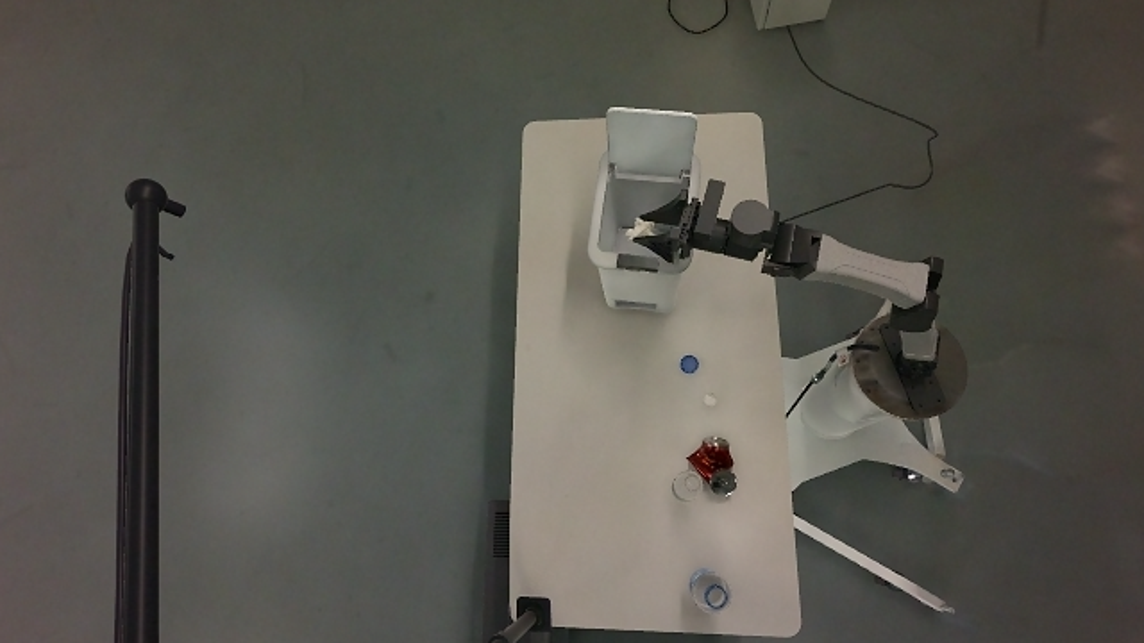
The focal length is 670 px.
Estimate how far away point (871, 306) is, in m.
2.255
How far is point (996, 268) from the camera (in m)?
2.247
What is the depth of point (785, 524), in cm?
139.5
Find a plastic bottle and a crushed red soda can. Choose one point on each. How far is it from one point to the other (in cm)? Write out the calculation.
Plastic bottle: pixel (714, 601), depth ~ 136.5 cm
Crushed red soda can: pixel (708, 459), depth ~ 142.0 cm
Difference in the image plane ~ 27.8 cm
Depth difference = 142.0 - 136.5 = 5.5 cm
Straight-line distance = sqrt(difference in the image plane**2 + depth difference**2) = sqrt(27.8**2 + 5.5**2) = 28.3 cm
